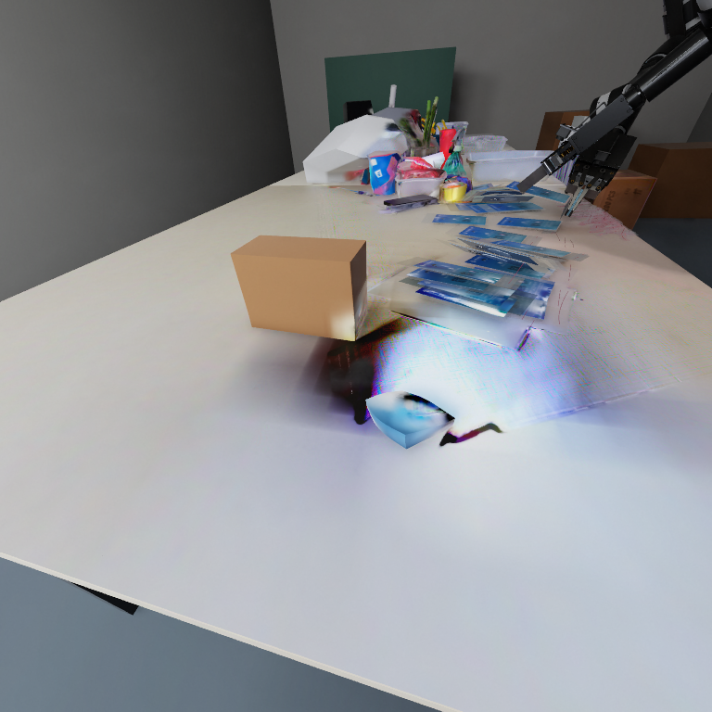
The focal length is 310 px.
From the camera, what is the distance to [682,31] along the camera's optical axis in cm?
84.7

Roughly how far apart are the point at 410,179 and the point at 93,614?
152.8 centimetres

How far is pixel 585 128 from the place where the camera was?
60.4 cm

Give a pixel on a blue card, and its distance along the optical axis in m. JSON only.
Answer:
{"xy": [502, 206], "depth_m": 0.906}

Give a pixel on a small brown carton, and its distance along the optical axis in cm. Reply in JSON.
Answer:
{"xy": [331, 292], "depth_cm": 38.5}

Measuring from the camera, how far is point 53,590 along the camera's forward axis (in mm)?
840

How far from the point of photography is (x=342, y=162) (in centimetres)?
120.7

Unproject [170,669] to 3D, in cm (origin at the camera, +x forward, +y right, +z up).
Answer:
(70.8, -42.7, -72.1)

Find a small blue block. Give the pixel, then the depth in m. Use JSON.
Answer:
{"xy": [395, 408], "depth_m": 0.292}

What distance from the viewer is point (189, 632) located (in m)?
0.76

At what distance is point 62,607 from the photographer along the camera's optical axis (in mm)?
808

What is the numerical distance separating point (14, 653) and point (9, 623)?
0.08 metres

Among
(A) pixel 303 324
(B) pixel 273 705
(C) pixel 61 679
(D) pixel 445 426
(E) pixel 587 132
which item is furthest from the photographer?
(C) pixel 61 679

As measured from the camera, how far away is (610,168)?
0.72 meters

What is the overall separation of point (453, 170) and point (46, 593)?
5.930ft

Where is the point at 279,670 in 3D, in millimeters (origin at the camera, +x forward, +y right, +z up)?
(700, -174, -714)

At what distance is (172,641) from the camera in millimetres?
747

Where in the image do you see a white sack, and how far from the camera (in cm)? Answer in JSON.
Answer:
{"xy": [351, 159], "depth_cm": 116.3}

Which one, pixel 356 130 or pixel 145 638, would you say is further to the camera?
pixel 356 130

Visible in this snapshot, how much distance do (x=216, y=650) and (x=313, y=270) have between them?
0.92m

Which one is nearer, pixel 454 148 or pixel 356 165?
pixel 454 148
